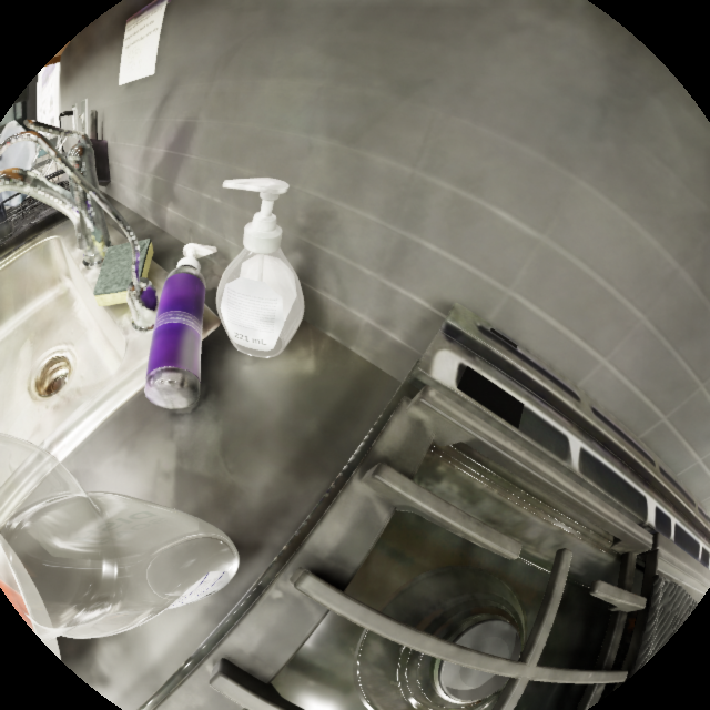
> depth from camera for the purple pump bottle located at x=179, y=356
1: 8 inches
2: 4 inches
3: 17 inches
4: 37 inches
1
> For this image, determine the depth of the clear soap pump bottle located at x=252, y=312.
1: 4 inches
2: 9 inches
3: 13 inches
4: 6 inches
2
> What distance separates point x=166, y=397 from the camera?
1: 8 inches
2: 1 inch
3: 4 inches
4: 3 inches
1
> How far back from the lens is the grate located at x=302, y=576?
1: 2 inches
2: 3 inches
2
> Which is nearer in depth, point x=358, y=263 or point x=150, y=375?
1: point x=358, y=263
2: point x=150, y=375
2
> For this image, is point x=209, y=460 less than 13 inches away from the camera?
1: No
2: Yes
2
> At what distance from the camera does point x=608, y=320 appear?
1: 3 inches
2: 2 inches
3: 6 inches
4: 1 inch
3
